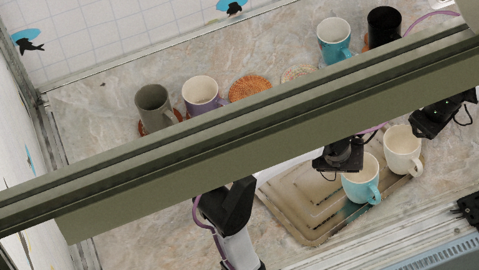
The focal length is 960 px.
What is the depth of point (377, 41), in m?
2.291
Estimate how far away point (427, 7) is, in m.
2.416
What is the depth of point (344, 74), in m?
1.095
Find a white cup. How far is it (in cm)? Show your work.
Position in the image: (405, 160)
Edges: (401, 123), (403, 174)
Size in the image = √((403 - 401)² + (174 - 123)²) = 51 px
Real size ≈ 11.4 cm
Distance = focal length × real size / size in the image = 960 × 11.4 / 51 = 214.6 cm
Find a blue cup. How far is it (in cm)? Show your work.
Position in the image: (329, 47)
Edges: (318, 45), (351, 34)
Size in the image = √((351 - 318)² + (45 - 34)²) = 35 px
Real size ≈ 8.2 cm
Distance = focal length × real size / size in the image = 960 × 8.2 / 35 = 224.9 cm
